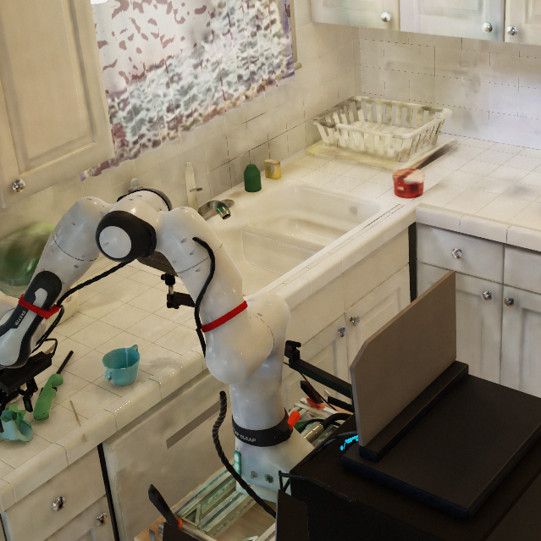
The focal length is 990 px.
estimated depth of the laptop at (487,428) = 1.9 metres.
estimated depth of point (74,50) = 2.4 metres.
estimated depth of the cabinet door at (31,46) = 2.3 metres.
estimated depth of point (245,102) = 3.5 metres.
